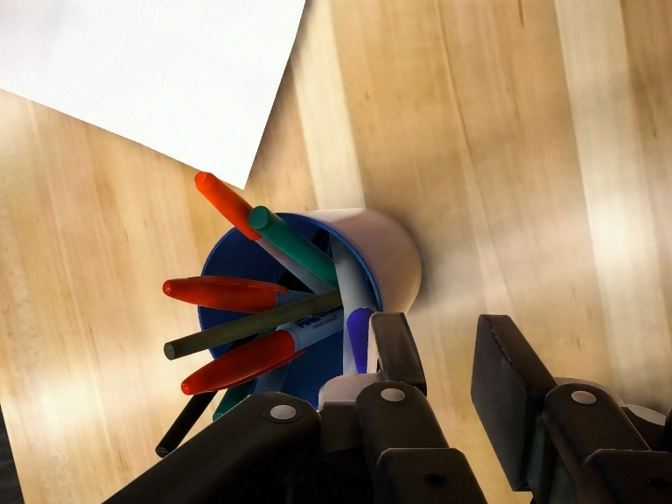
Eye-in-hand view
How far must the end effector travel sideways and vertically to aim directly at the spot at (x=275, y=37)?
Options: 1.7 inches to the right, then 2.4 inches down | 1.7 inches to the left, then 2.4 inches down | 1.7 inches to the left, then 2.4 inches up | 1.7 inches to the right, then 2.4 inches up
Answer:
1.7 inches to the left, then 2.4 inches up
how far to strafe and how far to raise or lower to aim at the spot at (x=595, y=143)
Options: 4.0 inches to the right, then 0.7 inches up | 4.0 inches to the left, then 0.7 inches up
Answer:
4.0 inches to the right, then 0.7 inches up
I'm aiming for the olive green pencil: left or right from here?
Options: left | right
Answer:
left
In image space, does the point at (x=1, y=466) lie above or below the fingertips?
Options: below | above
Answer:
below
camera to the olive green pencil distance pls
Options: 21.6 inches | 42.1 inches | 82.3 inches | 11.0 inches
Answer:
11.0 inches
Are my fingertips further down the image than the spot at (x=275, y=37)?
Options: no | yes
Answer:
yes
